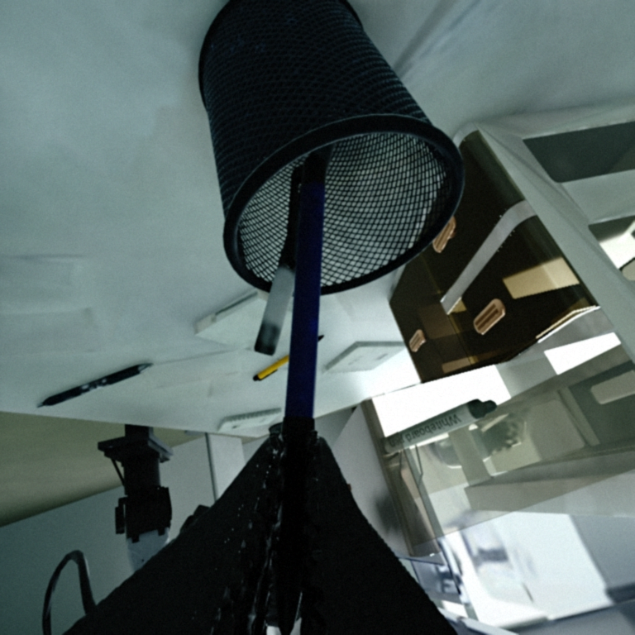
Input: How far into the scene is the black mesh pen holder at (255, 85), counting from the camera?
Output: 0.116 m
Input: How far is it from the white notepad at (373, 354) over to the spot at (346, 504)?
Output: 0.499 m
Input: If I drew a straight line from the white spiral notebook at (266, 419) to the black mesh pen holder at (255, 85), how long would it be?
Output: 0.692 m
